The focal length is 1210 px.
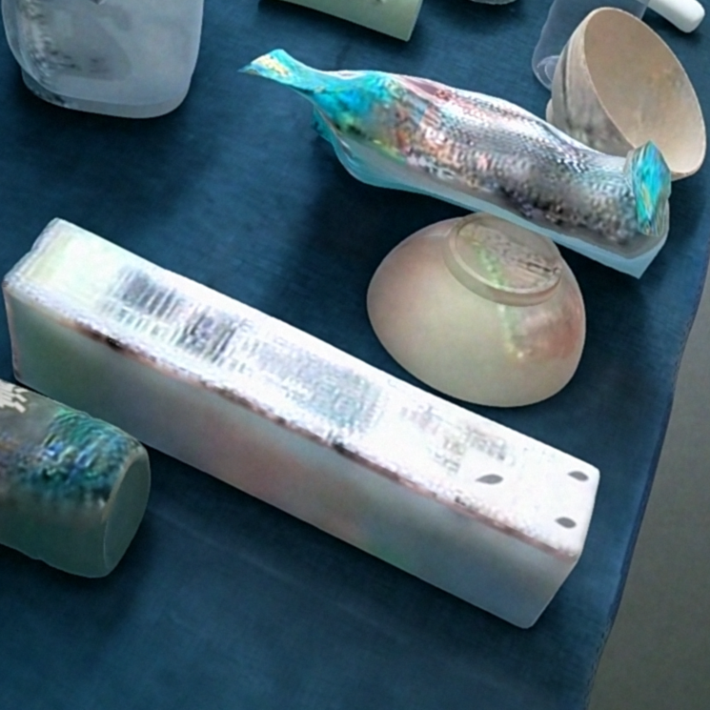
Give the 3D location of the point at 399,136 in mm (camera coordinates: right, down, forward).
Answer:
(21, -104, 580)

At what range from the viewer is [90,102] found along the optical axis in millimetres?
699

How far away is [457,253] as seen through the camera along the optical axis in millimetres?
605

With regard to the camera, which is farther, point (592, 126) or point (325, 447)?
point (592, 126)

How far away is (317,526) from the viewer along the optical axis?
0.552m

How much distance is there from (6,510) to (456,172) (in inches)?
10.12

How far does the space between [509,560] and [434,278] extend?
16.5 cm

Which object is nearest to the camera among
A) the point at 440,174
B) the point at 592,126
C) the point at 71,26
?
the point at 440,174

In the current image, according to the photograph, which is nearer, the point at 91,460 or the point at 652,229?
the point at 91,460

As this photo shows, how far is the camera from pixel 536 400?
625 mm

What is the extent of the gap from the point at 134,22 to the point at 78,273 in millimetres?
169

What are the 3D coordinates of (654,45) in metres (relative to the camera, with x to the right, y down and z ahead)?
(0.187, -0.194, 0.758)

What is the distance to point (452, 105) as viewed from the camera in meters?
0.597

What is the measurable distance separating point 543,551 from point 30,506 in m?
0.206

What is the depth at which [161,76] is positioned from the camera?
2.180ft

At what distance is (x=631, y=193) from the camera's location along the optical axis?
1.837 feet

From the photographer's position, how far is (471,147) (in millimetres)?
579
